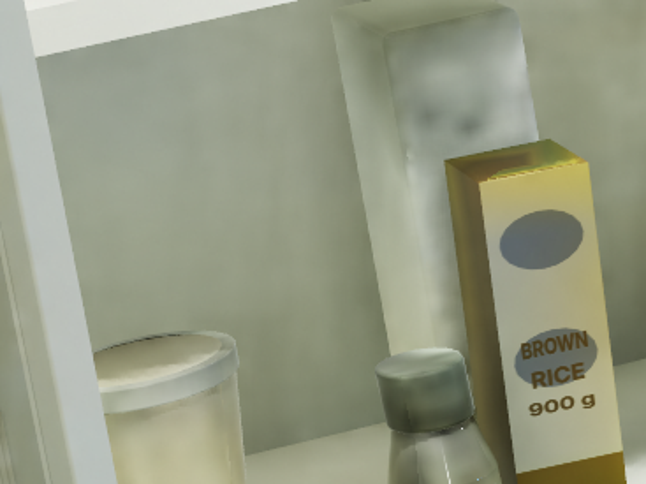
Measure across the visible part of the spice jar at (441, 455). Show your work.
Physical span ≈ 4.2 cm
Endpoints: (387, 467), (489, 446)
Span in pixels = √((489 − 387)² + (467 − 446)²) = 104 px
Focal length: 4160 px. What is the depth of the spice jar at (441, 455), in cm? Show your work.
Distance from the camera = focal length × physical span / span in pixels = 4160 × 4.2 / 104 = 168.0 cm
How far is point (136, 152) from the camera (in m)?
1.859
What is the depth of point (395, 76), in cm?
173.4
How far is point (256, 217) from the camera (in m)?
1.883
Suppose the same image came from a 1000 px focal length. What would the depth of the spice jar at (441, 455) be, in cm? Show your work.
Distance from the camera = focal length × physical span / span in pixels = 1000 × 4.2 / 104 = 40.4 cm
